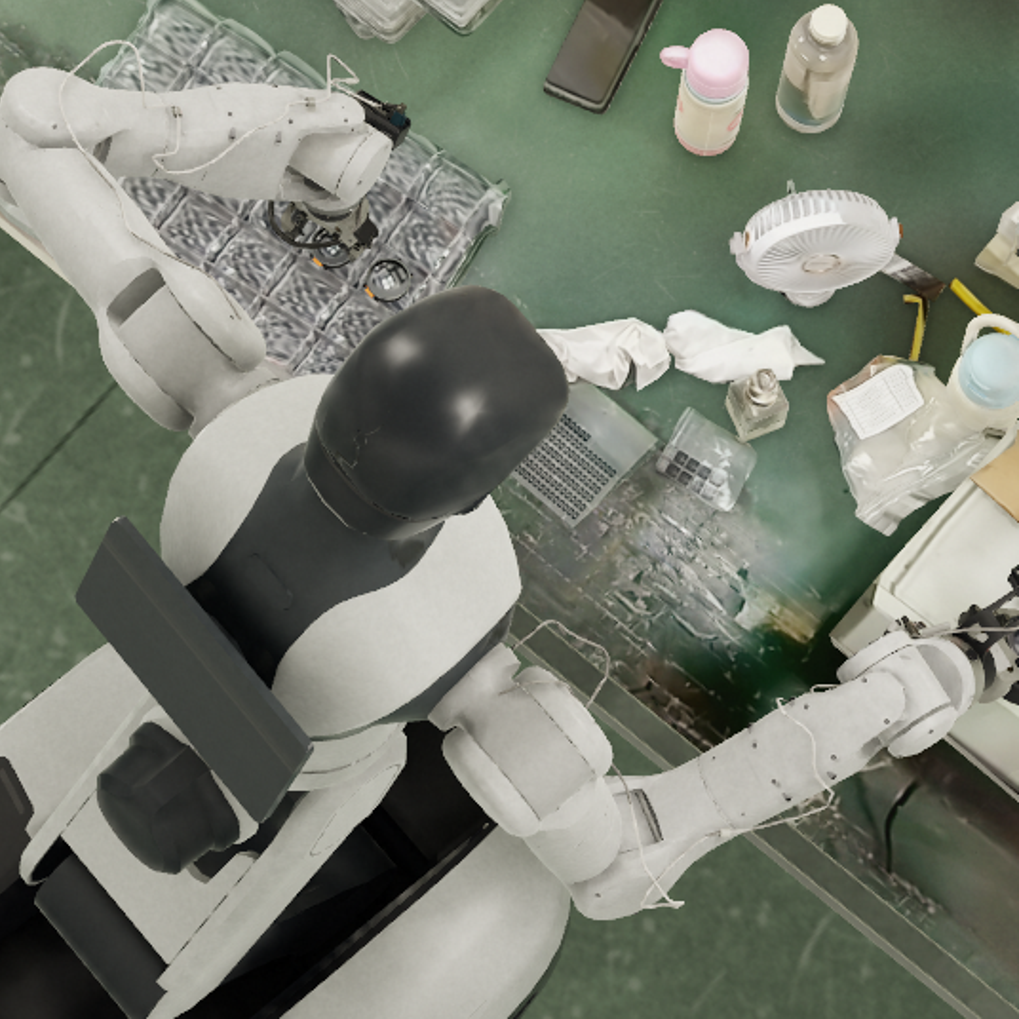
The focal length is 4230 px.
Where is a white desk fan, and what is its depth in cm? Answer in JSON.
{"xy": [827, 253], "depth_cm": 428.8}
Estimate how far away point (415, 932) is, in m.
4.599
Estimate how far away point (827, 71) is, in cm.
433.4
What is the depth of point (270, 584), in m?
3.697
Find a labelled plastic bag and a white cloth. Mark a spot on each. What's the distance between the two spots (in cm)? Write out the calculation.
Labelled plastic bag: at (890, 407), depth ≈ 434.7 cm
White cloth: at (713, 346), depth ≈ 441.0 cm
Offset in the image plane ≈ 18.6 cm
Depth offset = 441.0 - 434.7 = 6.3 cm
Straight-line distance = √(offset in the image plane² + depth offset²) = √(18.6² + 6.3²) = 19.6 cm
